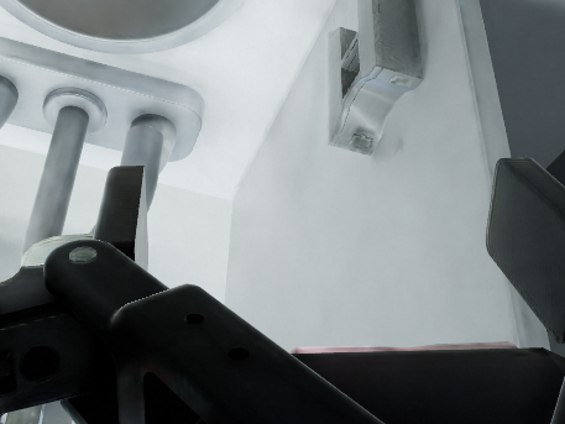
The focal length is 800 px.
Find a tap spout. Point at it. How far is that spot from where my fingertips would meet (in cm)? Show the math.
Where the fingertips would meet: at (309, 188), depth ≈ 17.5 cm
Tap spout: at (71, 135), depth ≈ 47.1 cm
Ahead = object depth - fingertip depth = 47.1 - 17.5 = 29.6 cm
Right of the fingertips ≈ -10.2 cm
Down from the fingertips ≈ -3.3 cm
Straight-line distance = √(ahead² + right² + down²) = √(29.6² + (-10.2)² + (-3.3)²) = 31.5 cm
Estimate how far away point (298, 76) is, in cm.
47.8
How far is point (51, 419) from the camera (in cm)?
174.0
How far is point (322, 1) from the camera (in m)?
0.437
